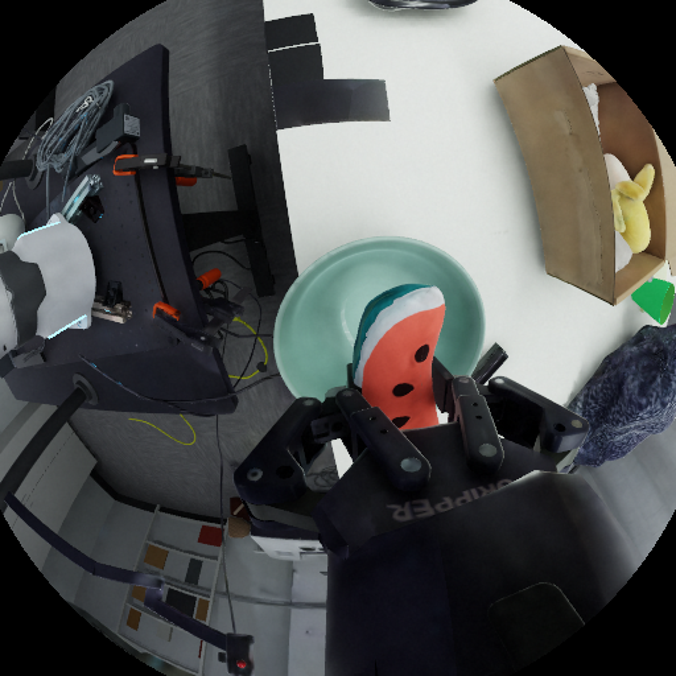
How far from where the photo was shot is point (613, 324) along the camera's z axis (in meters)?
0.281

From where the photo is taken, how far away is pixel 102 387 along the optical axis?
38.6 cm

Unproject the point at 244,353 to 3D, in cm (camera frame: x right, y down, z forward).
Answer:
(-44.1, 7.2, 118.4)

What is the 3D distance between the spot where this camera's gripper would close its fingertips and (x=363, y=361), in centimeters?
5.0

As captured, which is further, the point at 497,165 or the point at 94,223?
the point at 94,223

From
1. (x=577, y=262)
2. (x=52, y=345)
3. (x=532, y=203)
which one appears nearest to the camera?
(x=577, y=262)

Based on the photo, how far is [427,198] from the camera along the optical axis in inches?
8.54

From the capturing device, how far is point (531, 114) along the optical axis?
0.425 ft

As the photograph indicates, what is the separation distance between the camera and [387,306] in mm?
116

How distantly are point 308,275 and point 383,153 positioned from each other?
14.7cm

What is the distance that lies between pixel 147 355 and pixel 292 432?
0.393 m

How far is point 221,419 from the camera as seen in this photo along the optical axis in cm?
139.3

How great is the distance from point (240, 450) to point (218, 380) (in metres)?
1.418

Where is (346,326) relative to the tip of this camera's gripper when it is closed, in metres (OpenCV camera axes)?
(-0.026, -0.033, 0.098)

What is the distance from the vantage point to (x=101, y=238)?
24.5cm

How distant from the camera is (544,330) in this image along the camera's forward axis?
0.285 m

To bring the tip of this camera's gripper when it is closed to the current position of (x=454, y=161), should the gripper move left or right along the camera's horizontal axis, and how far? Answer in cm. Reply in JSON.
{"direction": "right", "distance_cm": 8.0}

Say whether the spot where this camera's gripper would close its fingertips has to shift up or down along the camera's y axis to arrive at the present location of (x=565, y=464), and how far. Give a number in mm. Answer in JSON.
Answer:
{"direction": "down", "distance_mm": 29}

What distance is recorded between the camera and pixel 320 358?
0.249 metres

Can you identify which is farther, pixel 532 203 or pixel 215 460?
pixel 215 460

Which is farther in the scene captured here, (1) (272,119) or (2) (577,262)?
(1) (272,119)

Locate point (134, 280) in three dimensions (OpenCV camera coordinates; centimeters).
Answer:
(-28.3, -8.0, 27.9)

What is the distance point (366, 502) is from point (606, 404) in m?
0.510

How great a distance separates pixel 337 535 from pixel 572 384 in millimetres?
519

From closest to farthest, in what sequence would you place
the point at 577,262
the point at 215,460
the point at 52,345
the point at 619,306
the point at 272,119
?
the point at 577,262 → the point at 619,306 → the point at 52,345 → the point at 272,119 → the point at 215,460

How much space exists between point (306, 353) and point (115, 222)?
32.3 centimetres

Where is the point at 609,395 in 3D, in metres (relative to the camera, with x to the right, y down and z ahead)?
(0.460, 0.097, 0.262)
